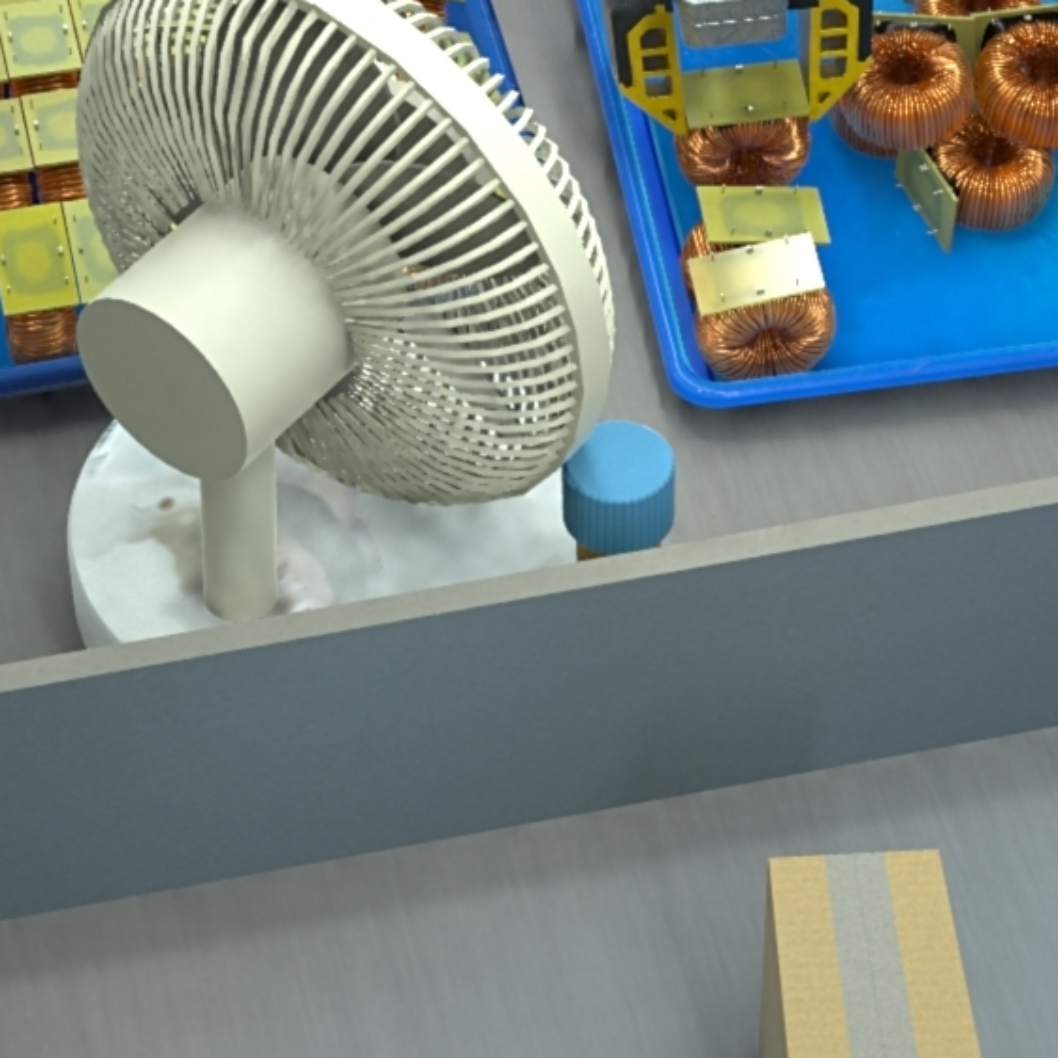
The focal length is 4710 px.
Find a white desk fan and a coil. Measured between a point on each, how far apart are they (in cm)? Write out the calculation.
White desk fan: pixel (268, 132), depth ~ 170.1 cm
Coil: pixel (1006, 81), depth ~ 193.9 cm
Offset across the image ~ 29.3 cm
Depth offset = 193.9 - 170.1 = 23.8 cm
Distance = sqrt(offset across the image**2 + depth offset**2) = sqrt(29.3**2 + 23.8**2) = 37.7 cm
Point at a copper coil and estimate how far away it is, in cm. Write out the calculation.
Pixel: (750, 315)
Edges: (695, 327), (829, 296)
Apparent size = sqrt((829 - 695)**2 + (327 - 296)**2) = 138 px
Actual size ~ 5.5 cm
Distance from the camera = focal length * actual size / apparent size = 4710 * 5.5 / 138 = 187.7 cm
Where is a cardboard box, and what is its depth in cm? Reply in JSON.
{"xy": [859, 983], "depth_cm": 157.4}
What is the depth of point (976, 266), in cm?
194.3
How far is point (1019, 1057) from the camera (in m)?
1.689
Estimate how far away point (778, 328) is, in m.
1.883
